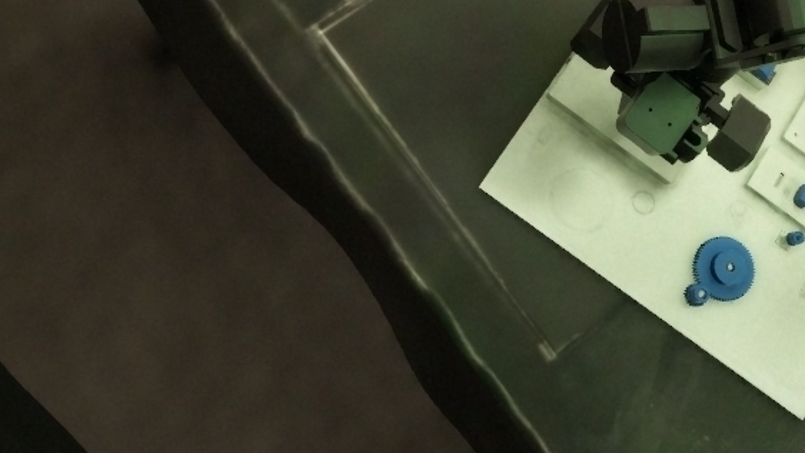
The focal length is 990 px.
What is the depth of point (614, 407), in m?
0.918
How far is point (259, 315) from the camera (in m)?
1.580
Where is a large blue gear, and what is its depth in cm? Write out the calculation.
Pixel: (717, 272)
Edges: (709, 240), (738, 298)
Apparent span = sqrt((738 - 709)**2 + (298 - 240)**2) = 65 px
Physical span ~ 6.2 cm
Distance = focal length * physical span / apparent span = 990 * 6.2 / 65 = 94.4 cm
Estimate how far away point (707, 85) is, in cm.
79.8
